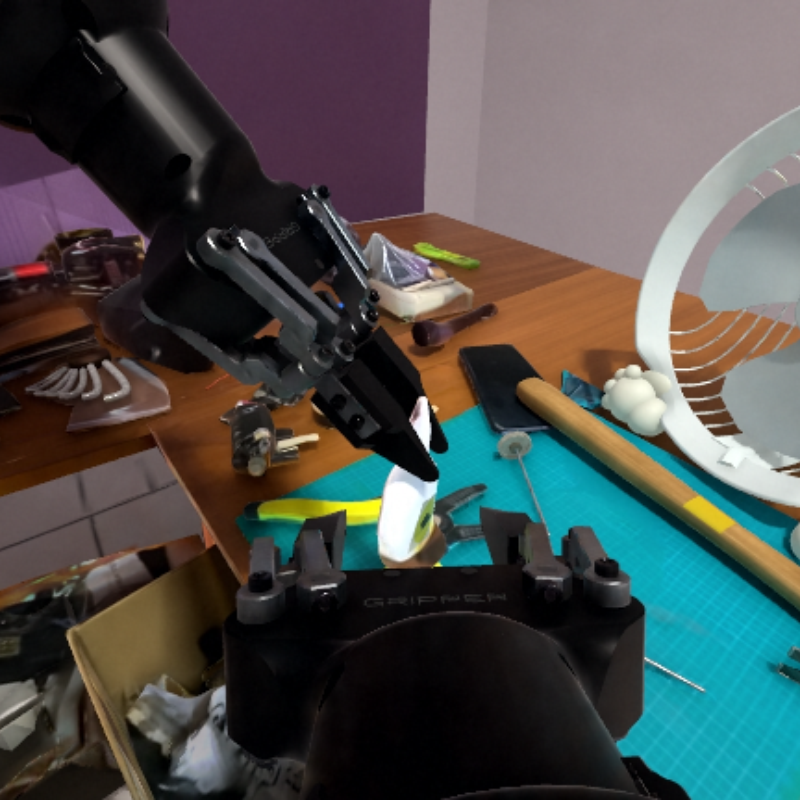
**Question:** gripper has to go right for the black phone at [493, 389]? Answer yes or no.
**Answer:** Yes.

**Question:** How far must you still advance to be level with the black phone at [493, 389]? Round it.
**Answer:** About 0.25 meters.

**Question:** What lateral offset do the fingertips have to make up to be aligned with point [197, 637]? Round it.
**Answer:** It's 0.19 meters left.

**Question:** What's the hand-relative offset to point [730, 539]? Round it.
**Answer:** Move 0.20 meters right, 0.04 meters down and 0.07 meters forward.

**Question:** For the black phone at [493, 389], give the up-or-down offset from the gripper's boresight in the wrist image. Round it.
**Answer:** Around 0.04 meters up, I think.

